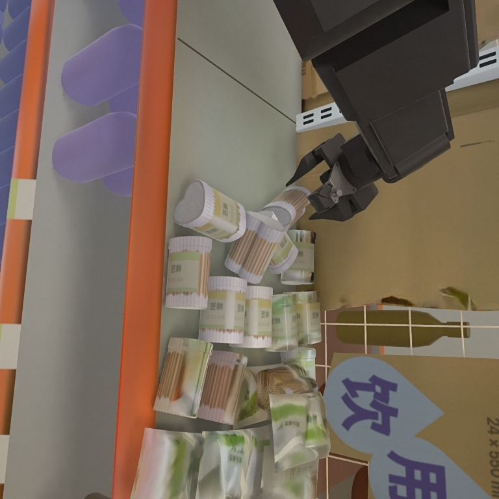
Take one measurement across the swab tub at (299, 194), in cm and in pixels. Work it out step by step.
Real span ~ 4.6 cm
Opposite edges: (282, 191), (302, 214)
Span in pixels = sqrt((302 - 282)**2 + (214 - 191)**2) = 30 px
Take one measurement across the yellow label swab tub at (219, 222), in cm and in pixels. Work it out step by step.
Real span ~ 5.2 cm
Opposite edges: (212, 238), (232, 199)
Span in pixels = sqrt((232 - 212)**2 + (238 - 199)**2) = 44 px
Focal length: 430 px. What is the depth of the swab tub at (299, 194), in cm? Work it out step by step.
Depth = focal length * real span / span in pixels = 430 * 4.6 / 30 = 65.9 cm
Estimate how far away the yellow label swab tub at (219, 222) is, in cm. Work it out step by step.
Depth = focal length * real span / span in pixels = 430 * 5.2 / 44 = 50.8 cm
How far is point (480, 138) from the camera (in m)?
0.565
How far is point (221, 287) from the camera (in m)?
0.487
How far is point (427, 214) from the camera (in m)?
0.587
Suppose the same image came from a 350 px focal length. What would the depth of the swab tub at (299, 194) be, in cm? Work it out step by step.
Depth = focal length * real span / span in pixels = 350 * 4.6 / 30 = 53.7 cm
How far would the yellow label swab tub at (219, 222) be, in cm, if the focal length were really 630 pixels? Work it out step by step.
Depth = focal length * real span / span in pixels = 630 * 5.2 / 44 = 74.5 cm
